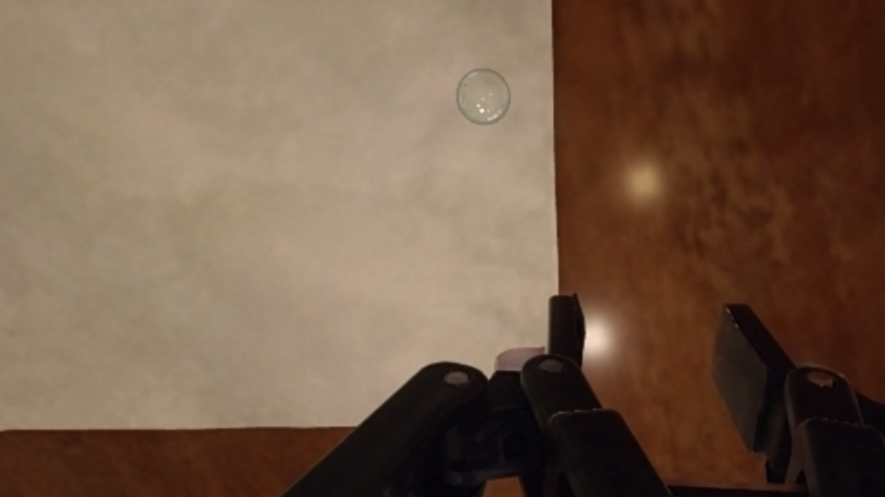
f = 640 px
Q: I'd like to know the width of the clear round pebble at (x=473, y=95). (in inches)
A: About 0.7 inches.
